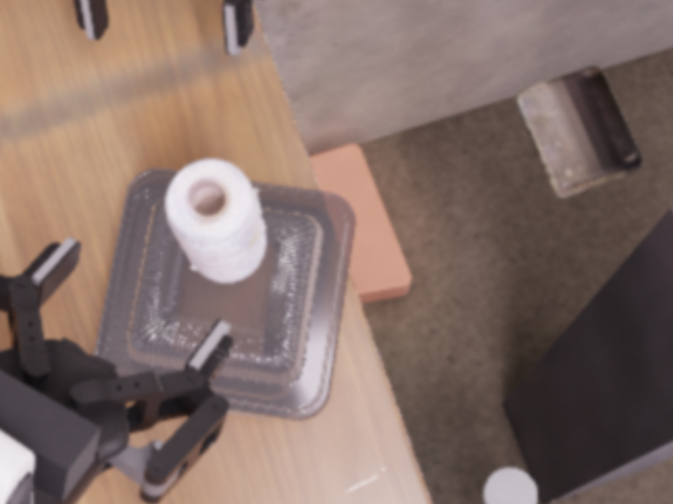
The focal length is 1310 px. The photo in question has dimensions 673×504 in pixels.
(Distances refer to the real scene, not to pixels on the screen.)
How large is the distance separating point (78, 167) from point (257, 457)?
0.240m

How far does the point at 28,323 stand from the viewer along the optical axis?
638 millimetres

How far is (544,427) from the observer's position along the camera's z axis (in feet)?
5.060

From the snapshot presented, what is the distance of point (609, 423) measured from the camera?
1.261 m

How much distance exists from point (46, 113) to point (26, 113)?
0.049 ft

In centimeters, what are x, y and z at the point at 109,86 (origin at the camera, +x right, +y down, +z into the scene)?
(-16.3, -11.9, 93.2)

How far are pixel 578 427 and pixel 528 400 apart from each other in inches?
7.74

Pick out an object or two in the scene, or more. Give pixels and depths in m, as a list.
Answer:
- white string roll (215, 207): 0.771 m

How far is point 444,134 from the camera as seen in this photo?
185.0cm

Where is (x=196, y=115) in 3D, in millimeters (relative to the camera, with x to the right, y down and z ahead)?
(-99, -97, 927)

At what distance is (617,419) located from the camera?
1.228 metres

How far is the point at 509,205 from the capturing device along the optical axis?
182.4 cm

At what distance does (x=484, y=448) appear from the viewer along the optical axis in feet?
5.688

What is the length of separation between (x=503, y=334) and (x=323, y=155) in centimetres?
34.0

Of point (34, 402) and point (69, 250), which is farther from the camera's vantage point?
point (69, 250)

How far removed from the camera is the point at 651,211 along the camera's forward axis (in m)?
1.824
